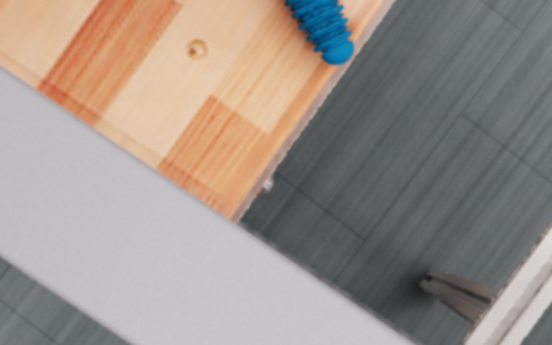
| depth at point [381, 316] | 1427 millimetres |
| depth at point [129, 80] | 740 millimetres |
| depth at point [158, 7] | 741 millimetres |
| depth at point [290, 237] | 1488 millimetres |
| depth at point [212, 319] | 443 millimetres |
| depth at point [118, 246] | 443 millimetres |
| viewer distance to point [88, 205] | 443 millimetres |
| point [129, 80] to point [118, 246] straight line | 304 millimetres |
